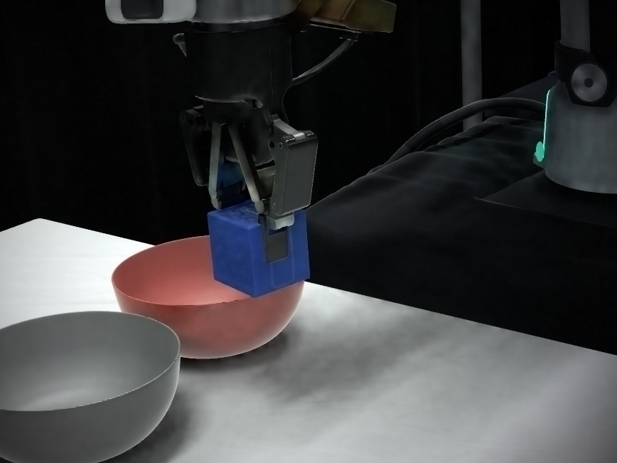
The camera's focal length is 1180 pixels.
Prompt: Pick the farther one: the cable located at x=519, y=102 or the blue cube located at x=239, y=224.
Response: cable

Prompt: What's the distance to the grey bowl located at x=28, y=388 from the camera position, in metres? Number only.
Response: 0.93

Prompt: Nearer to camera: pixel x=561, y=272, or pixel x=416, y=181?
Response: pixel x=561, y=272

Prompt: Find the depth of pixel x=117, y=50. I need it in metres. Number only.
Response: 1.71

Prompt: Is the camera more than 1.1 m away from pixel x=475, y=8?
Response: Yes

